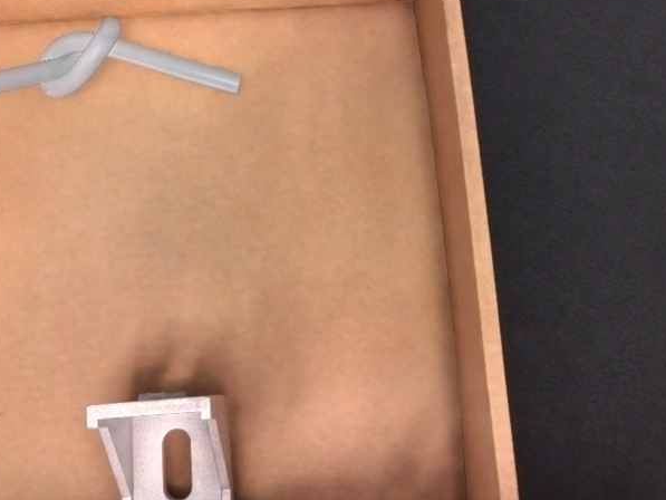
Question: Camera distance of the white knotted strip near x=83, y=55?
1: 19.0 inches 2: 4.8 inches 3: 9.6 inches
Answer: 3

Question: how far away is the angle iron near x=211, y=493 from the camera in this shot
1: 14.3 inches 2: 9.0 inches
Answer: 2

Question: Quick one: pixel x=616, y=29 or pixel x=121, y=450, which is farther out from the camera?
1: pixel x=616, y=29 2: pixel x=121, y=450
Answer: 1

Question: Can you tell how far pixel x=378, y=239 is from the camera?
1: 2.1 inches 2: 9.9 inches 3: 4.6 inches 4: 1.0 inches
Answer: 2

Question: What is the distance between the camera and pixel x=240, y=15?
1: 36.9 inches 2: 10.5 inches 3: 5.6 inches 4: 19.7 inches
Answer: 2

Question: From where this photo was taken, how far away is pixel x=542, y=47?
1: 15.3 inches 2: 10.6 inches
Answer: 2

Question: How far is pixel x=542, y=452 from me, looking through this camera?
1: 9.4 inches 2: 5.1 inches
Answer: 1

